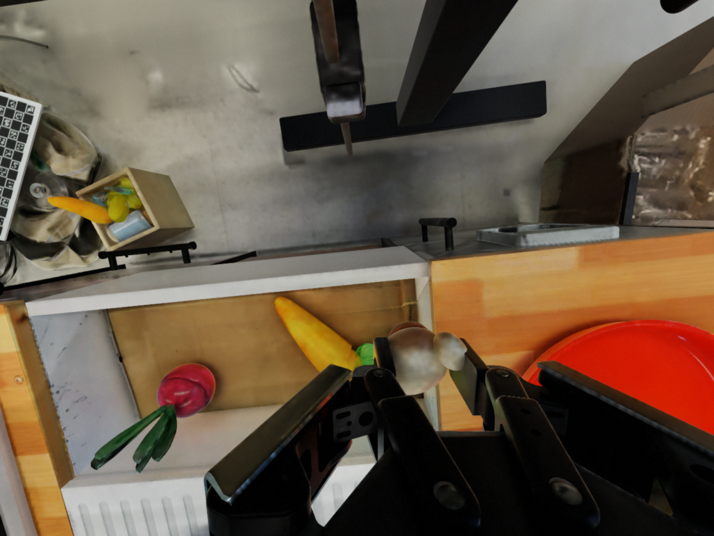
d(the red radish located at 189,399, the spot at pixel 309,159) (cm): 59.2
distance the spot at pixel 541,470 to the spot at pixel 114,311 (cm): 38.6
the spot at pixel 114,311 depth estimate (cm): 31.8
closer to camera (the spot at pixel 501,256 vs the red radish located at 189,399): spot at pixel 501,256
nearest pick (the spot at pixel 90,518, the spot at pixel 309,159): spot at pixel 90,518
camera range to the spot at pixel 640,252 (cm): 21.8
